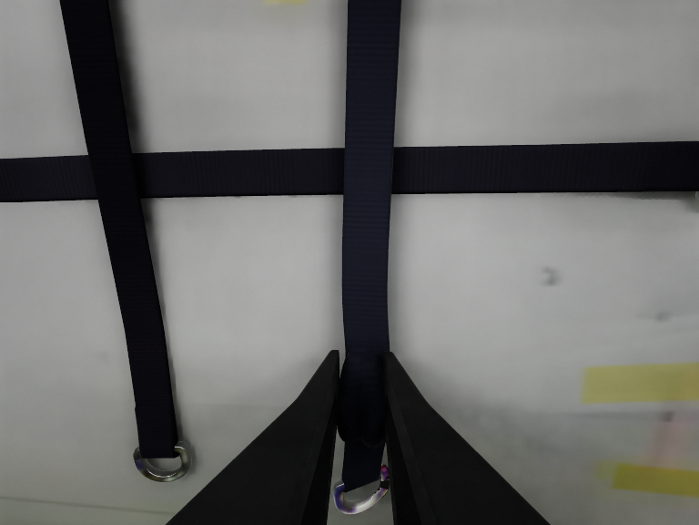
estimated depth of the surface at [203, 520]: 4.0 centimeters.
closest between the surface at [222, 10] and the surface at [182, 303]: The surface at [222, 10].
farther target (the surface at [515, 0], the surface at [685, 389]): The surface at [685, 389].
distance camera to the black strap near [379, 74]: 9.0 centimeters.
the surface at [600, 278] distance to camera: 10.7 centimeters.
